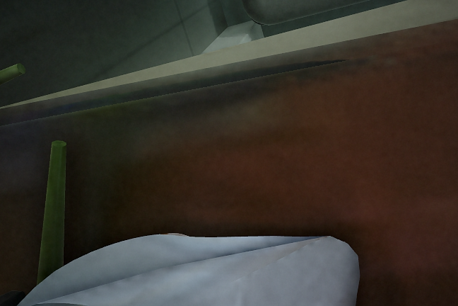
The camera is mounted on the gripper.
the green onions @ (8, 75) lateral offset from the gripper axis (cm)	5 left
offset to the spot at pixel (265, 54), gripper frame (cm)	1 right / 5 up / 5 forward
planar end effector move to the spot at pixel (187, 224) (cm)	1 left / 2 up
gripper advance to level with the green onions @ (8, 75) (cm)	3
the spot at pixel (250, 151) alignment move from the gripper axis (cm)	1 right / 4 up
